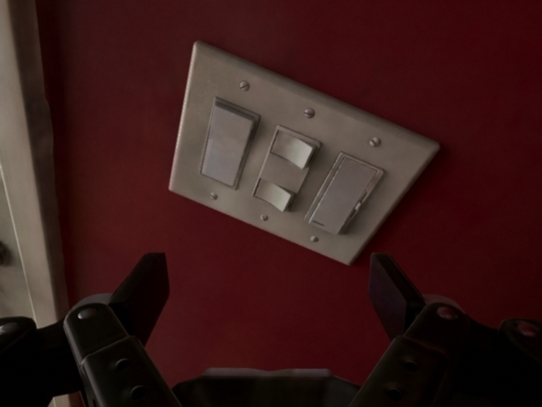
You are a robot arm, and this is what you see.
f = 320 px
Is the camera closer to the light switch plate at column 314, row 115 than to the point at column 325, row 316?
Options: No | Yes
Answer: Yes
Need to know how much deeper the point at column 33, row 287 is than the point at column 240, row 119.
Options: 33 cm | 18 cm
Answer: 18 cm
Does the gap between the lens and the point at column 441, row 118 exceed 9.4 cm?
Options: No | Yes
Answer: Yes
